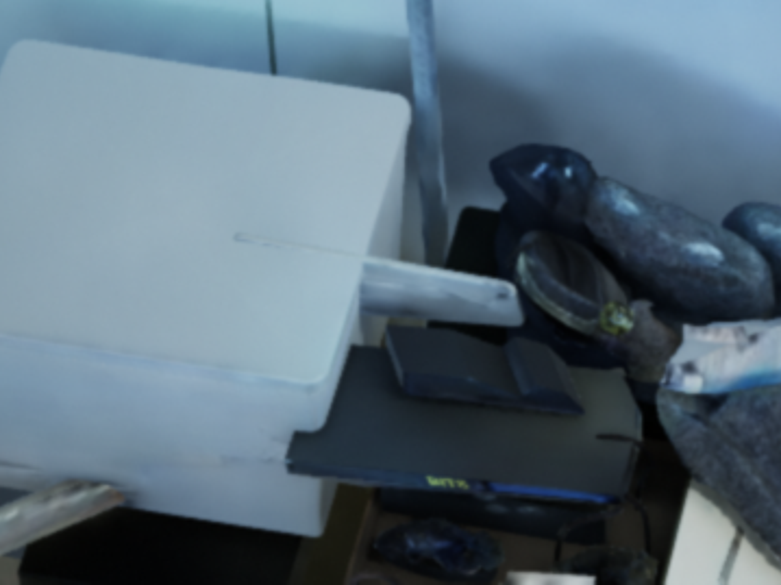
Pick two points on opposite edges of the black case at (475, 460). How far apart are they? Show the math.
Real span ≈ 17.4 cm
Endpoints: (465, 526), (495, 346)
Span in pixels = √((495 - 465)² + (526 - 346)²) = 182 px
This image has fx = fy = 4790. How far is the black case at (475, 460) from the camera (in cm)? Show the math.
Depth = focal length · real span / span in pixels = 4790 · 17.4 / 182 = 457.9 cm
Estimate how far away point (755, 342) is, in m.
4.464
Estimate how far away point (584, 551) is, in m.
4.408
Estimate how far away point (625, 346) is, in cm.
448.8
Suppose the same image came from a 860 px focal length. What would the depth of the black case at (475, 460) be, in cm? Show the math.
Depth = focal length · real span / span in pixels = 860 · 17.4 / 182 = 82.2 cm
